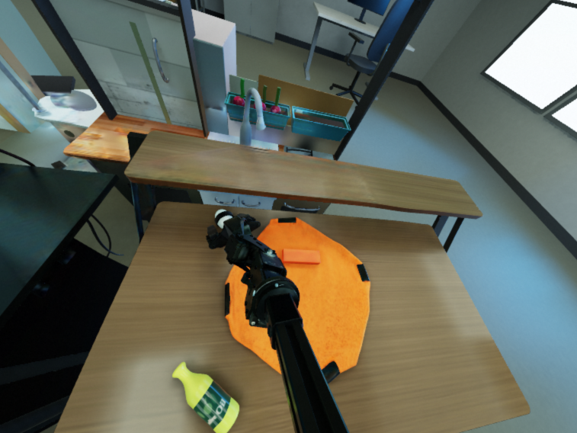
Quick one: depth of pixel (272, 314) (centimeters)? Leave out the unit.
13.7

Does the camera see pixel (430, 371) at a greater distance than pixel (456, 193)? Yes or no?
No

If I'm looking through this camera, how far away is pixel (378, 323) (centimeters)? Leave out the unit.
36.0

